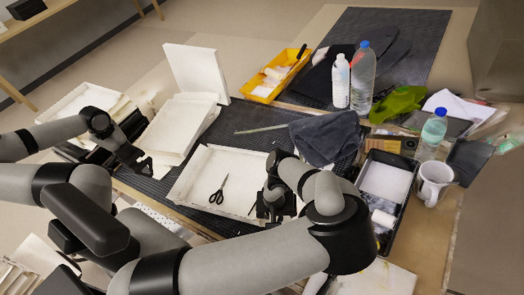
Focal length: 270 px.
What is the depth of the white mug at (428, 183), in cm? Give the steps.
Physical size ≈ 11.8 cm
Endpoints: (416, 194), (449, 166)
Size in the image = √((449 − 416)² + (194 − 166)²) = 43 px
Distance = focal length × physical size / size in the image = 270 × 11.8 / 43 = 74.1 cm
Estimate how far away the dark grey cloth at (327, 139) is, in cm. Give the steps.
Physical size ≈ 23.7 cm
Endpoints: (296, 147), (359, 132)
Size in the image = √((359 − 296)² + (147 − 132)²) = 65 px
Distance = focal length × physical size / size in the image = 270 × 23.7 / 65 = 98.4 cm
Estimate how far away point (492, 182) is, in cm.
160.0
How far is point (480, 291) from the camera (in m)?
1.284
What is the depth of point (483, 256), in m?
1.373
